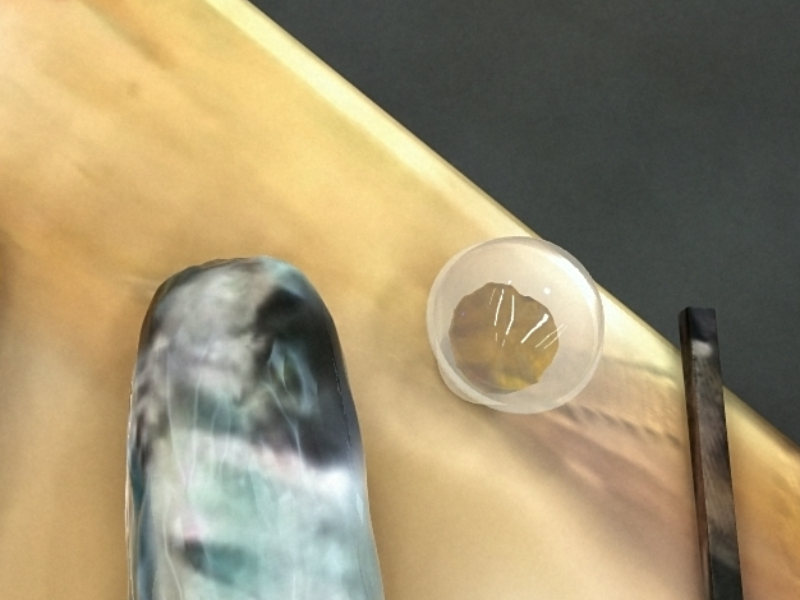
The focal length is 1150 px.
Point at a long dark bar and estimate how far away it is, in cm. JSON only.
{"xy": [715, 513], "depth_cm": 58.9}
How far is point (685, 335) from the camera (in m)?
0.63
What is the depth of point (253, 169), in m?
0.65
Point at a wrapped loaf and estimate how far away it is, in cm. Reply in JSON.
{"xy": [231, 349], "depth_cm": 50.3}
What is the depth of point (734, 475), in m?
0.61
